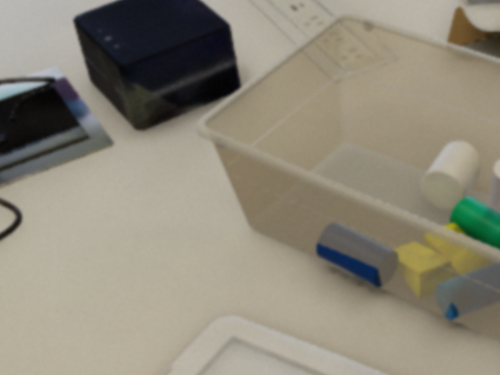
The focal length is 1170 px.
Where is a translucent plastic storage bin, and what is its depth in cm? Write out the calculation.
Position in the image: (342, 140)
Edges: (380, 288), (486, 55)
Apparent size = sqrt((486 - 380)^2 + (288 - 55)^2) = 256 px
True size ≈ 20.9 cm
Depth = focal length * true size / apparent size = 1170 * 20.9 / 256 = 95.5 cm
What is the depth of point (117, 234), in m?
1.002
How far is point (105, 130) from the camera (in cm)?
111.2
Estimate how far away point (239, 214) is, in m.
1.005
